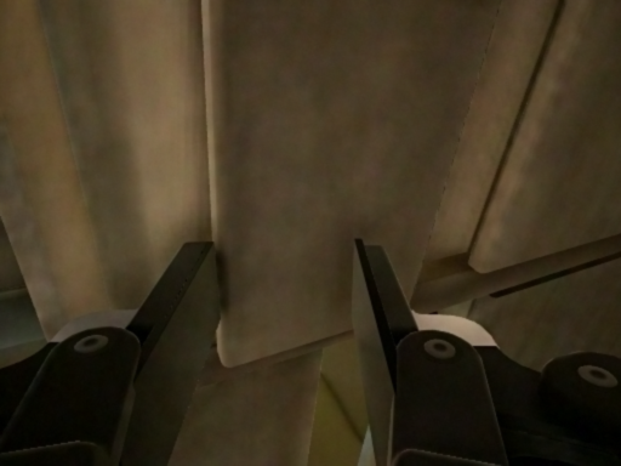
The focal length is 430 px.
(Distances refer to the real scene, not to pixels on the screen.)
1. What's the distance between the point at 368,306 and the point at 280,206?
It comes to 3.3 cm.
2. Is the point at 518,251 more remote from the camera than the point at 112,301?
Yes
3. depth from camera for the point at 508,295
Depth: 20.3 cm.
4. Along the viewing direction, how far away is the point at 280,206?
Around 9.7 cm.
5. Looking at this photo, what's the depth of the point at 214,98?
About 7.9 cm.
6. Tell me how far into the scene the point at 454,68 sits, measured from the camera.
The depth is 9.8 cm.
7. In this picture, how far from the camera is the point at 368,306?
It's about 7.6 cm away.
